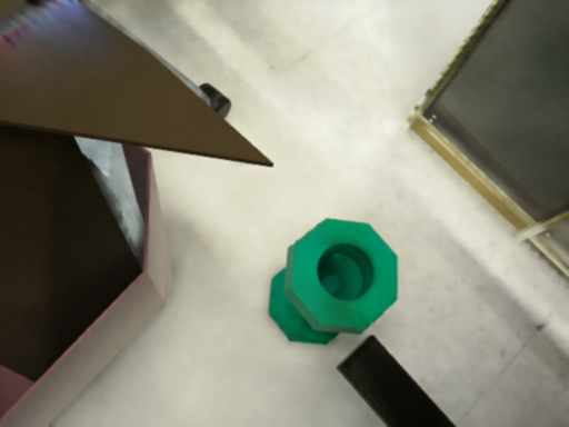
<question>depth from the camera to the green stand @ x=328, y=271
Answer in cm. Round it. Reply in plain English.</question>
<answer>The distance from the camera to the green stand @ x=328, y=271 is 62 centimeters.</answer>
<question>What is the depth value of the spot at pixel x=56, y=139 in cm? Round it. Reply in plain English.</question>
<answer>From the lens, the spot at pixel x=56, y=139 is about 24 centimeters away.</answer>
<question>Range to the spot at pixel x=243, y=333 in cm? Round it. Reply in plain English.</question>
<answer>The z-distance from the camera to the spot at pixel x=243, y=333 is 71 centimeters.</answer>
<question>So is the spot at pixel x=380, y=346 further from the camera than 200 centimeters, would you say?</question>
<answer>No</answer>
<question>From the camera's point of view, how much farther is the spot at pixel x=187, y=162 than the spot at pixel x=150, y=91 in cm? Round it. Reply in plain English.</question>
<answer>Seen from the camera, the spot at pixel x=187, y=162 lies further off than the spot at pixel x=150, y=91 by about 57 centimeters.</answer>
